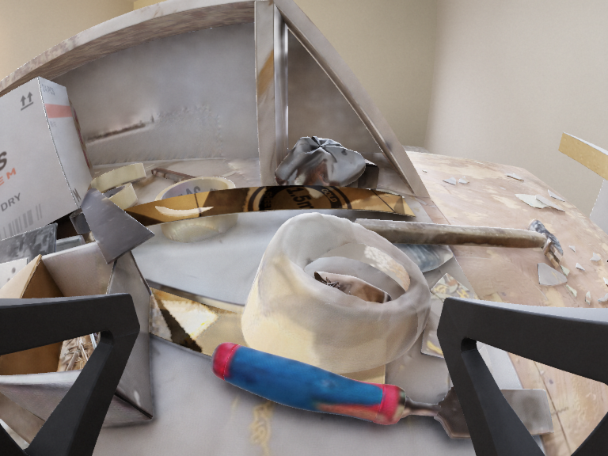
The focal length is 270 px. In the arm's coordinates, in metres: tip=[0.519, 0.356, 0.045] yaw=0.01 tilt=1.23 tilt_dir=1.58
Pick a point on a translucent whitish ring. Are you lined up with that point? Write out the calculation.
Translucent whitish ring: at (350, 331)
Going straight down, the gripper lands at: (291, 422)
Offset right in the image ≈ 0.033 m
Offset up in the image ≈ 0.044 m
Image right, in the arm's axes = (cos(yaw), sin(yaw)) = (cos(0.01), sin(0.01)) = (1.000, 0.010)
Image up, in the arm's axes = (-sin(yaw), cos(yaw)) = (-0.010, 1.000)
Move = offset right × image right + offset up × image up = 0.033 × (1.000, 0.010) + 0.044 × (-0.010, 1.000) = (0.033, 0.044) m
Target = tip + move = (0.519, 0.356) + (0.033, 0.044) = (0.552, 0.400) m
Length of the move = √(0.033² + 0.044²) = 0.055 m
Lined up (within 0.02 m)? 0.055 ≥ 0.02, so no
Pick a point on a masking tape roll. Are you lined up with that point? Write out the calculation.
Masking tape roll: at (136, 170)
Going straight down, the gripper lands at: (291, 422)
Offset right in the image ≈ -0.267 m
Offset up in the image ≈ 0.317 m
Image right, in the arm's axes = (cos(yaw), sin(yaw)) = (cos(0.01), sin(0.01)) = (1.000, 0.010)
Image up, in the arm's axes = (-sin(yaw), cos(yaw)) = (-0.010, 1.000)
Move = offset right × image right + offset up × image up = -0.267 × (1.000, 0.010) + 0.317 × (-0.010, 1.000) = (-0.270, 0.314) m
Target = tip + move = (0.519, 0.356) + (-0.270, 0.314) = (0.249, 0.670) m
Length of the move = √((-0.270)² + 0.314²) = 0.414 m
Lined up (within 0.02 m)? 0.414 ≥ 0.02, so no
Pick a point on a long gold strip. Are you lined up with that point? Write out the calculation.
Long gold strip: at (264, 203)
Going straight down, the gripper lands at: (291, 422)
Offset right in the image ≈ -0.037 m
Offset up in the image ≈ 0.207 m
Image right, in the arm's axes = (cos(yaw), sin(yaw)) = (cos(0.01), sin(0.01)) = (1.000, 0.010)
Image up, in the arm's axes = (-sin(yaw), cos(yaw)) = (-0.010, 1.000)
Move = offset right × image right + offset up × image up = -0.037 × (1.000, 0.010) + 0.207 × (-0.010, 1.000) = (-0.039, 0.207) m
Target = tip + move = (0.519, 0.356) + (-0.039, 0.207) = (0.480, 0.563) m
Length of the move = √((-0.039)² + 0.207²) = 0.211 m
Lined up (within 0.02 m)? 0.211 ≥ 0.02, so no
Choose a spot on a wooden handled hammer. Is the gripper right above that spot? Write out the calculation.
Wooden handled hammer: at (504, 236)
Going straight down, the gripper lands at: (291, 422)
Offset right in the image ≈ 0.242 m
Offset up in the image ≈ 0.163 m
Image right, in the arm's axes = (cos(yaw), sin(yaw)) = (cos(0.01), sin(0.01)) = (1.000, 0.010)
Image up, in the arm's axes = (-sin(yaw), cos(yaw)) = (-0.010, 1.000)
Move = offset right × image right + offset up × image up = 0.242 × (1.000, 0.010) + 0.163 × (-0.010, 1.000) = (0.240, 0.165) m
Target = tip + move = (0.519, 0.356) + (0.240, 0.165) = (0.759, 0.521) m
Length of the move = √(0.240² + 0.165²) = 0.291 m
Lined up (within 0.02 m)? 0.291 ≥ 0.02, so no
